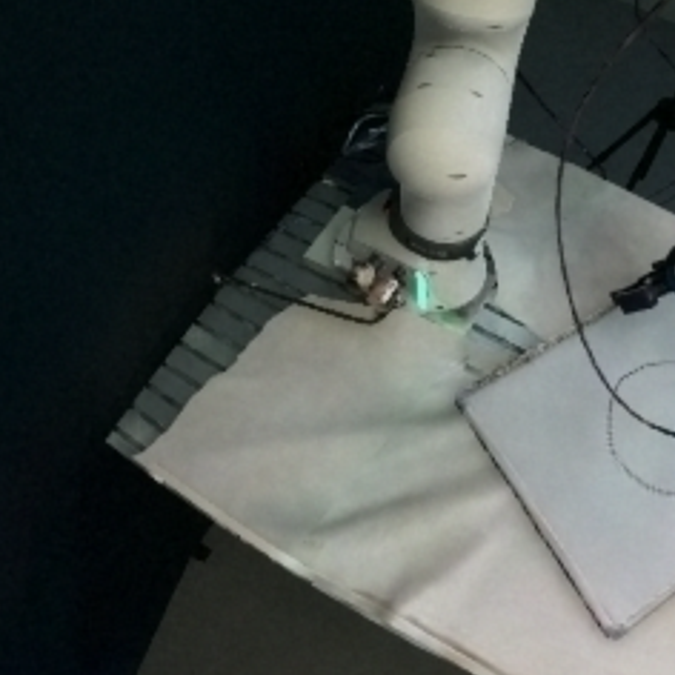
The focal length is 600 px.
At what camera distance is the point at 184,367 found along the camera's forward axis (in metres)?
0.858

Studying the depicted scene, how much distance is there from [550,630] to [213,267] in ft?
2.334

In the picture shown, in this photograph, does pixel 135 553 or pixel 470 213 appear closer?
pixel 470 213

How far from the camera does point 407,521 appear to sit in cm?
72.3

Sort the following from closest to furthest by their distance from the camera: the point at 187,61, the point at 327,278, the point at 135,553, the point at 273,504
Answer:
the point at 187,61 → the point at 273,504 → the point at 327,278 → the point at 135,553

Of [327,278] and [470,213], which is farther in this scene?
[327,278]

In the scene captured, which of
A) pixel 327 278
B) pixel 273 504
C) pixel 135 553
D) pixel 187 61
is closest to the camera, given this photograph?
pixel 187 61

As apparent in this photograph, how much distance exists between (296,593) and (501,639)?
0.845 metres

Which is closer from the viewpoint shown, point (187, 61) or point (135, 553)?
point (187, 61)

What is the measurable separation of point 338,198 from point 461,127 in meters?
0.510

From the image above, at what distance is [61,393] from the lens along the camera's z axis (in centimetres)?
72.5

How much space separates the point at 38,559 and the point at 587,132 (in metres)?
2.104

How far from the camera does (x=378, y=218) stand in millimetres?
784

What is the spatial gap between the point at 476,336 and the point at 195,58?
0.531 m

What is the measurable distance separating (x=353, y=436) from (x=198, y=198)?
38.6 centimetres

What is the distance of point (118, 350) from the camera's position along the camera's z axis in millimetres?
799

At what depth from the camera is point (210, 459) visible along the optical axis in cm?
78.9

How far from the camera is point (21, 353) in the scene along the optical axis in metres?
0.629

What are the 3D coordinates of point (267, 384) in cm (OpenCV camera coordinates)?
(-9.8, 6.6, 83.2)

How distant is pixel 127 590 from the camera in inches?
43.88

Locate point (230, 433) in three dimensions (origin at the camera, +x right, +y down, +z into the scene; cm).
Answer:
(-14.8, 13.1, 80.5)

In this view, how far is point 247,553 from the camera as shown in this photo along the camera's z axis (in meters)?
1.450

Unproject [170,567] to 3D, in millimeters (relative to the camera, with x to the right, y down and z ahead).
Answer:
(-399, 534, 1294)
